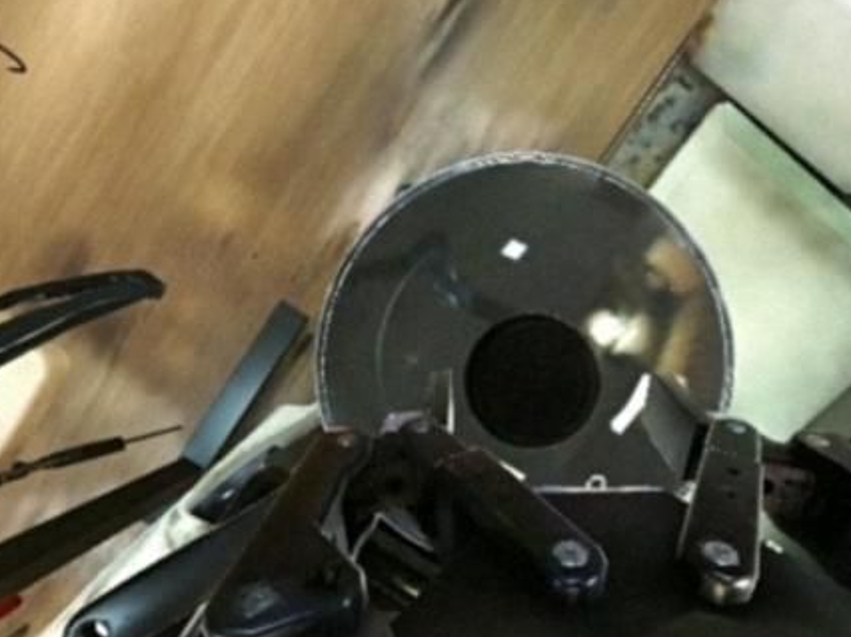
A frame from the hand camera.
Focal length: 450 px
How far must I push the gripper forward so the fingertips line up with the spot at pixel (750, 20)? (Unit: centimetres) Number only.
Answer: 15
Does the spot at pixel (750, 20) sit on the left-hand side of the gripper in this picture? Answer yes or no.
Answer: no
